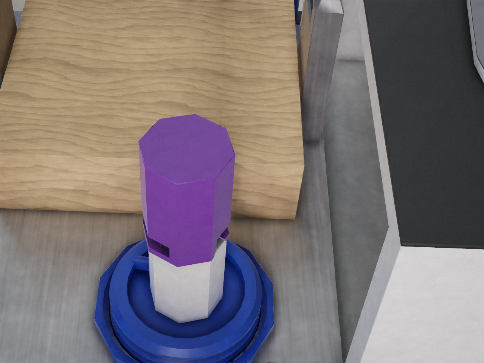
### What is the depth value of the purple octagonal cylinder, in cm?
23.6 cm.

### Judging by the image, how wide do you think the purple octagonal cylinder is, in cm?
2.8 cm.

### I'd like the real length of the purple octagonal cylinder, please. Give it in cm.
4.9 cm.

